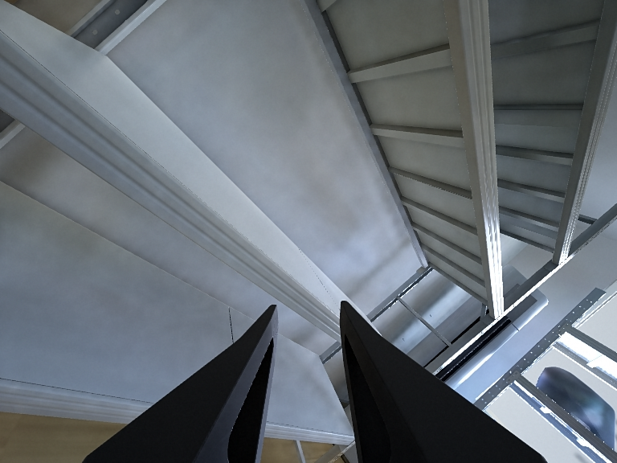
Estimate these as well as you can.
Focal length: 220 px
<question>How far from the camera would you say the white metal shelf rack at (435,72) is in cm? Use a full sentence.</question>
<answer>From where the picture was taken, the white metal shelf rack at (435,72) is about 44.5 cm away.</answer>
<question>How far from the camera would you say pixel (587,112) is in cm? Use a full sentence.</question>
<answer>From where the picture was taken, pixel (587,112) is about 54.4 cm away.</answer>
<question>How far from the camera would you say pixel (377,18) is in cm? Use a full sentence.</question>
<answer>From where the picture was taken, pixel (377,18) is about 46.4 cm away.</answer>
<question>How far from the camera would you say pixel (362,72) is in cm? Use a full sentence.</question>
<answer>From where the picture was taken, pixel (362,72) is about 58.1 cm away.</answer>
<question>How far from the camera would you say pixel (283,458) is in cm? Use a full sentence.</question>
<answer>From where the picture was taken, pixel (283,458) is about 113.5 cm away.</answer>
<question>How far from the camera would you say pixel (333,313) is in cm? Use a full sentence.</question>
<answer>From where the picture was taken, pixel (333,313) is about 49.7 cm away.</answer>
